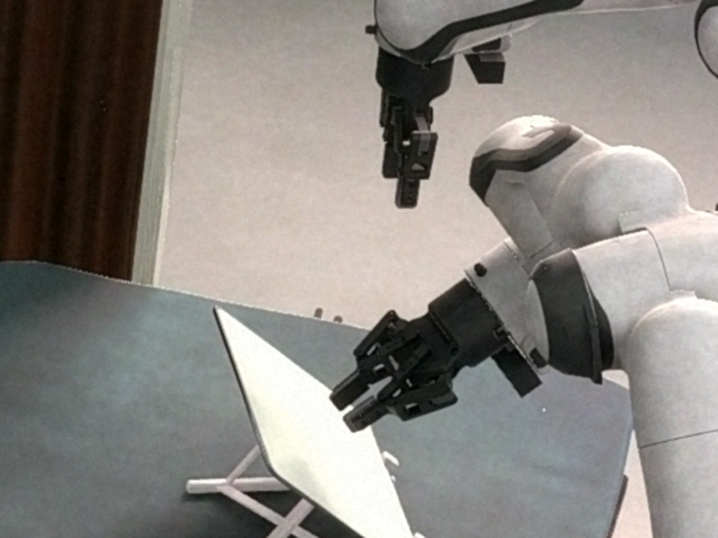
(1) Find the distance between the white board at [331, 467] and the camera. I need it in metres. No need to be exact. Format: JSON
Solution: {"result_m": 3.6}
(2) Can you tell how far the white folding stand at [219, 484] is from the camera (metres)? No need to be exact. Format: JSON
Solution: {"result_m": 3.7}
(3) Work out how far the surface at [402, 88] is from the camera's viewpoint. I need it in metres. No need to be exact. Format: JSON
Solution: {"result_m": 3.7}
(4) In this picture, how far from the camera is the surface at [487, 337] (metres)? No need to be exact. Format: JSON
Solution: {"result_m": 3.5}
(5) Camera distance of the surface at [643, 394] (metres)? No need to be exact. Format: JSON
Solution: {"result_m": 3.0}
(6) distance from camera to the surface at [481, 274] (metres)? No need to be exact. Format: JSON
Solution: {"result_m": 3.5}
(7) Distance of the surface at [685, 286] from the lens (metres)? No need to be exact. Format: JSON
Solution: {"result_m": 3.0}
